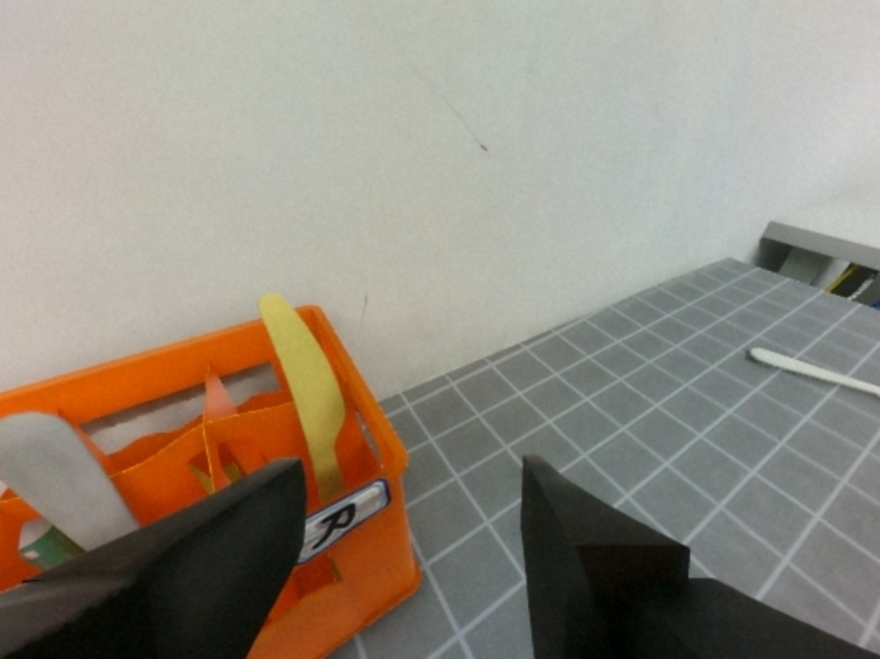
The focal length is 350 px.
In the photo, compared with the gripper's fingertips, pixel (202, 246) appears higher.
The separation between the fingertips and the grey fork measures 137 mm.
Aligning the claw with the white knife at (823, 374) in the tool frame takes 370 mm right and 40 mm down.
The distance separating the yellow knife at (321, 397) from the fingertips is 97 mm.
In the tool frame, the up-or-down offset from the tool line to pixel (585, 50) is 222 mm up.
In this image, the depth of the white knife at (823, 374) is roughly 337 mm.
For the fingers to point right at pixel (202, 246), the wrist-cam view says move up.
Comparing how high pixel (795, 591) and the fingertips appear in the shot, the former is lower.
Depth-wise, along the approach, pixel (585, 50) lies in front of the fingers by 210 mm.
